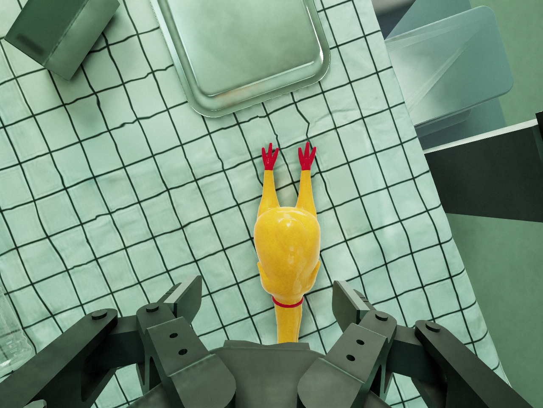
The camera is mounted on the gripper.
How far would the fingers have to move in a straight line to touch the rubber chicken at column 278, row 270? It's 0.077 metres.
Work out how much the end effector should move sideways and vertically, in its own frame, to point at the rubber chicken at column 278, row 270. It's 0.010 metres right and 0.016 metres down.
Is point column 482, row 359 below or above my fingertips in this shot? Point column 482, row 359 appears below the fingertips in the shot.
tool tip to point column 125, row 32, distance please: 0.339 metres in a straight line.
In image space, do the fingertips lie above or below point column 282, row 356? In the picture, the fingertips are above point column 282, row 356.
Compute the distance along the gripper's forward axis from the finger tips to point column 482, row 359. Approx. 0.132 metres.
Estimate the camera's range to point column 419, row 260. It's about 0.284 metres away.
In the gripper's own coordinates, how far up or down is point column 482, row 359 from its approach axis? Estimate: 0.162 metres down.
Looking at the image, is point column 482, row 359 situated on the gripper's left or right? It's right for point column 482, row 359.
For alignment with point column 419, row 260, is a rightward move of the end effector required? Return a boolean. True
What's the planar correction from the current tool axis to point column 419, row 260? You'd move 0.200 metres right and 0.027 metres down.
